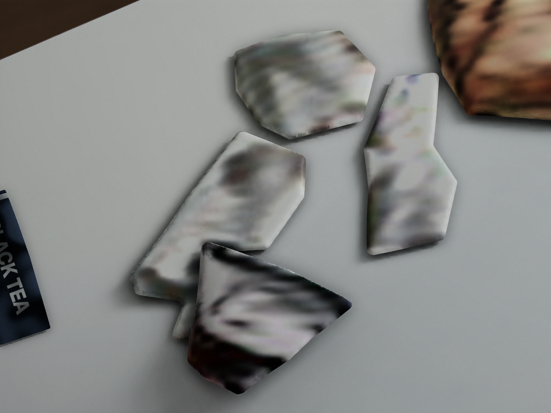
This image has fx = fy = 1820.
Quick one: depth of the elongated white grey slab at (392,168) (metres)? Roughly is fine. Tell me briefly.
The elongated white grey slab at (392,168) sits about 1.2 m away.
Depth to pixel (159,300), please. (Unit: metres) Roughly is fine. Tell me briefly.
I'd estimate 1.2 m.
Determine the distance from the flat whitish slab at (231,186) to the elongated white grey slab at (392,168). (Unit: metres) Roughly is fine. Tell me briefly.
Roughly 0.1 m.
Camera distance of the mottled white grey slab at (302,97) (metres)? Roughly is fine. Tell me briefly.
I'd say 1.2 m.
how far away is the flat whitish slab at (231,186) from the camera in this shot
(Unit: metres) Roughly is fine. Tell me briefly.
It's roughly 1.2 m from the lens.
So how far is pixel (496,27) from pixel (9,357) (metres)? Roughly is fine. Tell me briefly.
Roughly 0.4 m.
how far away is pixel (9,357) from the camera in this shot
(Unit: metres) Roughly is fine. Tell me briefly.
Somewhere near 1.2 m.
